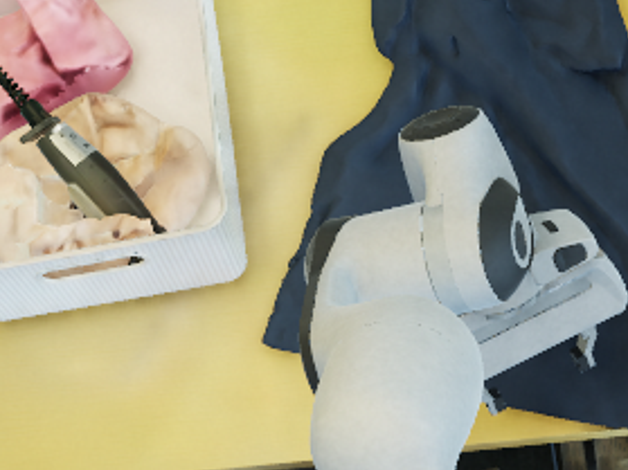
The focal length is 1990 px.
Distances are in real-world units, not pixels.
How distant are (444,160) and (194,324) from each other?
50.2 centimetres

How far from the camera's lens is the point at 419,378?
4.293 feet

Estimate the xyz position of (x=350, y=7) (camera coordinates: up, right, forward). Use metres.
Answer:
(0.244, 0.039, 2.154)

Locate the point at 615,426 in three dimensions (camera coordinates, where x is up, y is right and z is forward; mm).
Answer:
(-186, 293, 1924)

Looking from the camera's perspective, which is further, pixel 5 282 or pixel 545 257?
pixel 5 282

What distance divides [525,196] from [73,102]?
477mm

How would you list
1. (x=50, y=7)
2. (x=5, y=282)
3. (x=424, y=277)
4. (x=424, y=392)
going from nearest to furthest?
(x=424, y=392)
(x=424, y=277)
(x=5, y=282)
(x=50, y=7)

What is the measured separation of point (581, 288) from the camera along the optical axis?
1749mm

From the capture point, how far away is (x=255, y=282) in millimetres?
2045

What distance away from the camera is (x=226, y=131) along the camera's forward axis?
2050mm

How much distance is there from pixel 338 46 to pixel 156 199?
264 mm

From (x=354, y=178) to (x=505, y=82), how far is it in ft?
0.603

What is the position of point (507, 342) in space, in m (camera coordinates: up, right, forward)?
(-0.095, 0.170, 1.748)

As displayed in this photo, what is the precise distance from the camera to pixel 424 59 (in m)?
2.099

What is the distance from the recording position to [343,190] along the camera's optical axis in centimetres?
204.5

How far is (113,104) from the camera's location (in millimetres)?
2058

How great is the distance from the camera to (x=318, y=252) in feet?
5.284

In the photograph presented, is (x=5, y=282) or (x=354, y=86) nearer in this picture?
(x=5, y=282)

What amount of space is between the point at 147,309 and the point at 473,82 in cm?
41.1

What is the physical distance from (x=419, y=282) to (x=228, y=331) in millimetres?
478

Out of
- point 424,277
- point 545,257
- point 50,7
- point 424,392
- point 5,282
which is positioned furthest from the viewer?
point 50,7

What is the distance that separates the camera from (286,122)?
2.111 meters

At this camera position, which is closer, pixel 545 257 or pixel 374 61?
pixel 545 257
